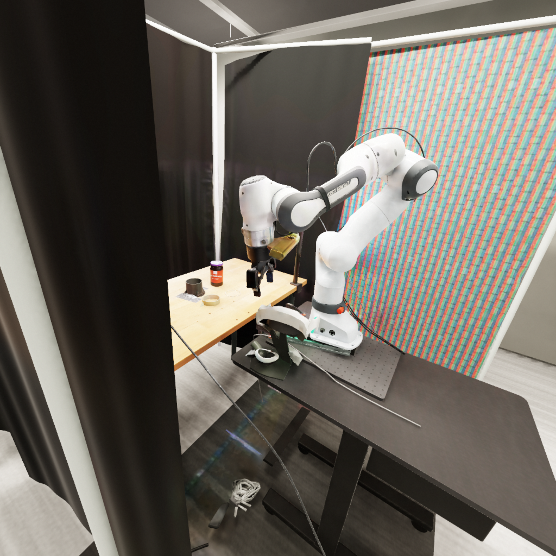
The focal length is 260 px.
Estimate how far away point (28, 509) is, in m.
1.150
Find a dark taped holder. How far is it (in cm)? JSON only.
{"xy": [191, 295], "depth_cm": 129.2}
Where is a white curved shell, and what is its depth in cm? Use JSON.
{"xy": [283, 324], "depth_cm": 84.8}
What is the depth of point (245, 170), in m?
1.787
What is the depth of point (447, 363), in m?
1.556
